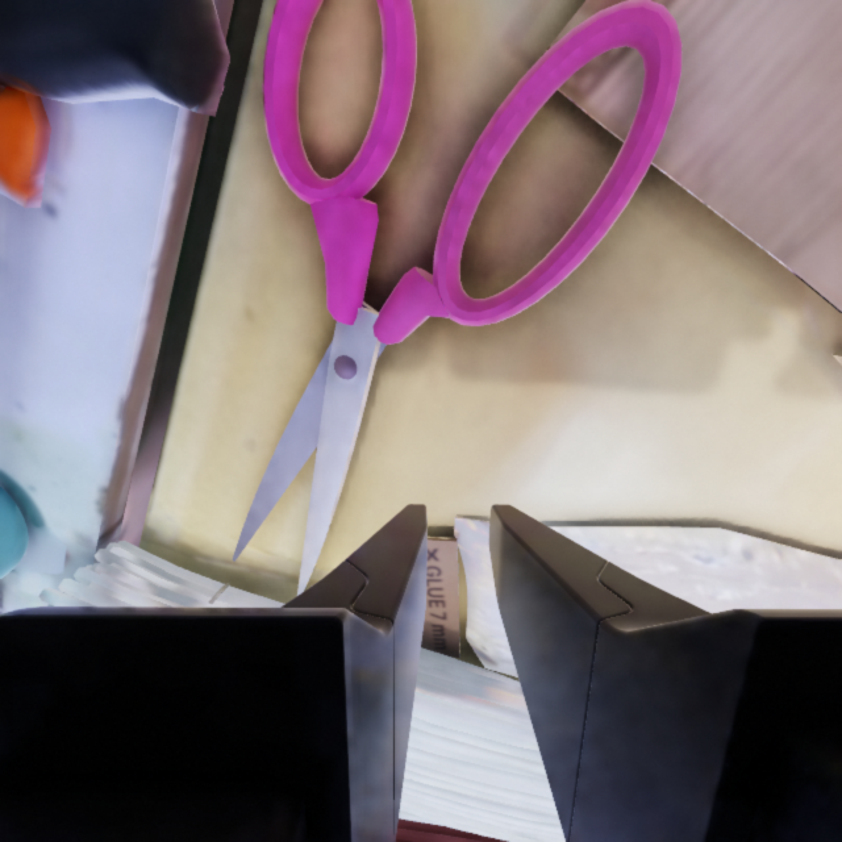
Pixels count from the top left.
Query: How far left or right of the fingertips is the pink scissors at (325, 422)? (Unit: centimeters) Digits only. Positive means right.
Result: -4.2
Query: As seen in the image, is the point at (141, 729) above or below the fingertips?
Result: below
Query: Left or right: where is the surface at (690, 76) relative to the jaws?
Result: right
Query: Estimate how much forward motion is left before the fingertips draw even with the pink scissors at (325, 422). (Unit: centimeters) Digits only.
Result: 6.9
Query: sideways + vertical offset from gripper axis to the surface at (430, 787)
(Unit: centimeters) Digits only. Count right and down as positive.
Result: [-0.4, 13.7]
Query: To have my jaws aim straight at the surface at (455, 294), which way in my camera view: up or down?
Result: up
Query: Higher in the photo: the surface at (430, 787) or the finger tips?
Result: the finger tips
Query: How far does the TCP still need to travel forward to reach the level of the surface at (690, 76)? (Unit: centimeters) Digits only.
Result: 3.6
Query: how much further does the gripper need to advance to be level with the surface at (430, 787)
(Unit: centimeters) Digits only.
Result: 4.4
